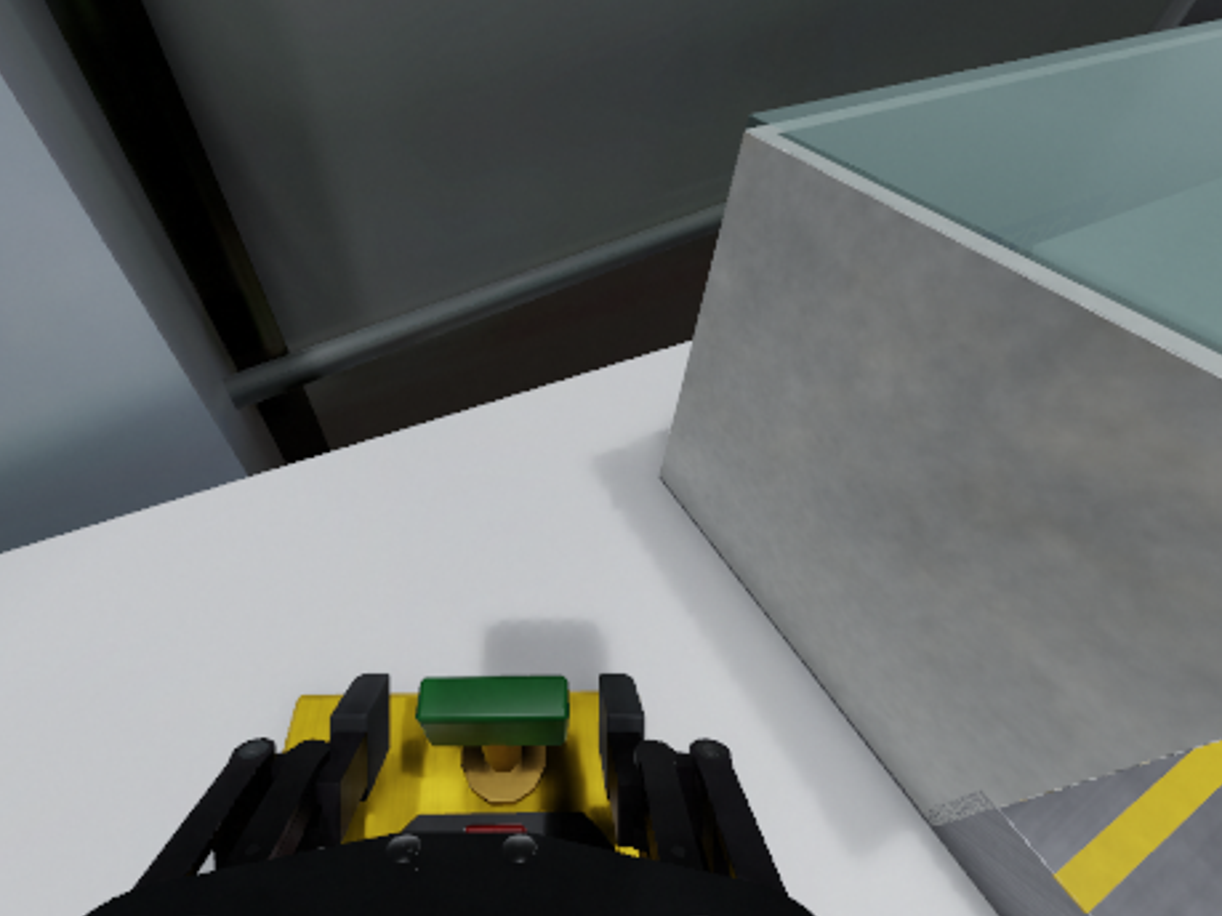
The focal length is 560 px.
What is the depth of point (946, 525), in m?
0.137
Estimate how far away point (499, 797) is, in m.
0.153
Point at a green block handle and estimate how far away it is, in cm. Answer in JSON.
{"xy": [499, 749], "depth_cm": 13.9}
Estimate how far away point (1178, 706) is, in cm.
10.5
